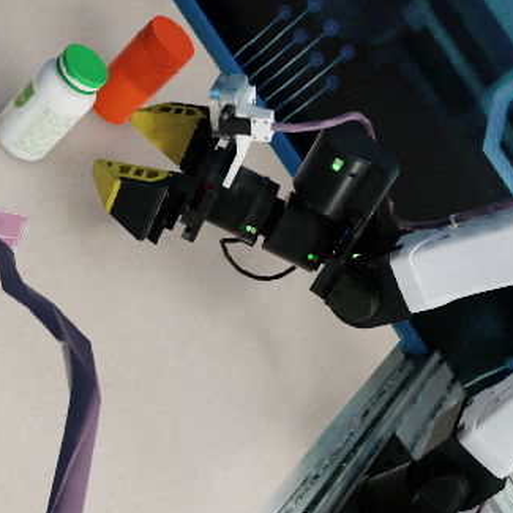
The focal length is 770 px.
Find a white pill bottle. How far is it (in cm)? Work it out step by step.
Pixel: (37, 134)
Edge pixels: (5, 148), (97, 56)
Size in pixels = sqrt((97 - 5)^2 + (148 - 56)^2) = 130 px
Actual size: about 11.2 cm
Depth = focal length * actual size / size in pixels = 770 * 11.2 / 130 = 66.3 cm
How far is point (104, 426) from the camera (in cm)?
58.6
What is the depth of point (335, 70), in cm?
97.7
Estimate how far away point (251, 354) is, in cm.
75.0
